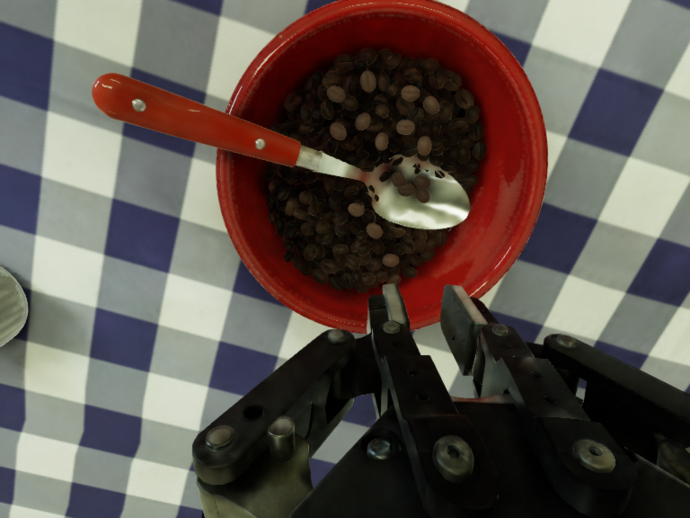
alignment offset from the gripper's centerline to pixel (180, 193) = 13.9 cm to the left; 3.2 cm up.
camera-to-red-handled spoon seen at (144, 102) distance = 15.4 cm.
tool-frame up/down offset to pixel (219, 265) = 1.6 cm down.
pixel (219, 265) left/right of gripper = Left.
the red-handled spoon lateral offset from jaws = 11.4 cm to the left.
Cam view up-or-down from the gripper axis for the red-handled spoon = Up.
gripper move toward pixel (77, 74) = 18.9 cm to the left; 10.1 cm up; 8.9 cm forward.
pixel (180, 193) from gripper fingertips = 16.7 cm.
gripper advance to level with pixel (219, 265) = 8.6 cm.
